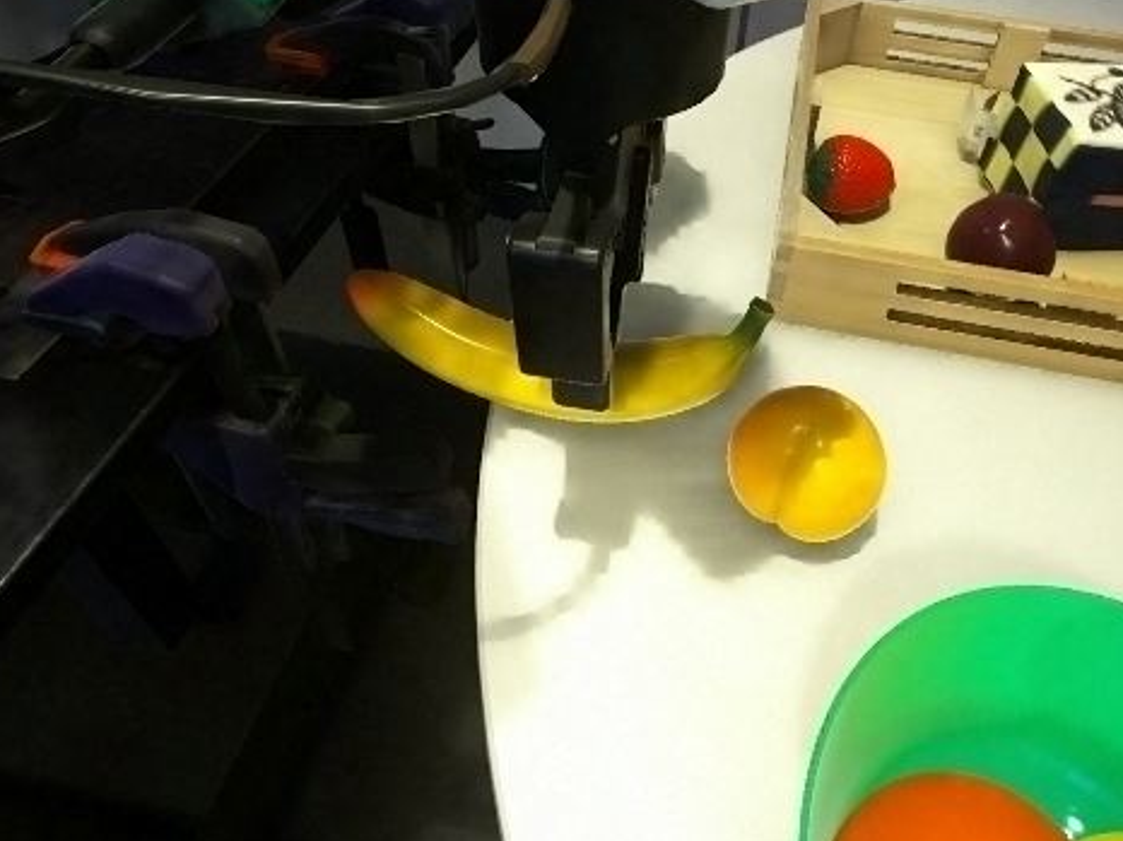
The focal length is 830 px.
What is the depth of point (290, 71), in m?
0.47
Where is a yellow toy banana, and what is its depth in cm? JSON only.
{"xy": [714, 357], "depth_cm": 32.8}
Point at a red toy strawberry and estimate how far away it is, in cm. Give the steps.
Position in the image: (863, 186)
Edges: (819, 146), (876, 204)
Apparent size = √((876 − 819)² + (204 − 146)²) = 81 px
True size ≈ 4.6 cm
Distance = focal length × true size / apparent size = 830 × 4.6 / 81 = 47.1 cm
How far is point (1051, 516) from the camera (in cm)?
35.1
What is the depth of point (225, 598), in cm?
104.9
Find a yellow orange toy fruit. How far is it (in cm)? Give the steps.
Position in the image: (835, 483)
Edges: (737, 422), (879, 498)
Apparent size = √((879 − 737)² + (498 − 422)²) = 161 px
True size ≈ 6.1 cm
Distance = focal length × true size / apparent size = 830 × 6.1 / 161 = 31.4 cm
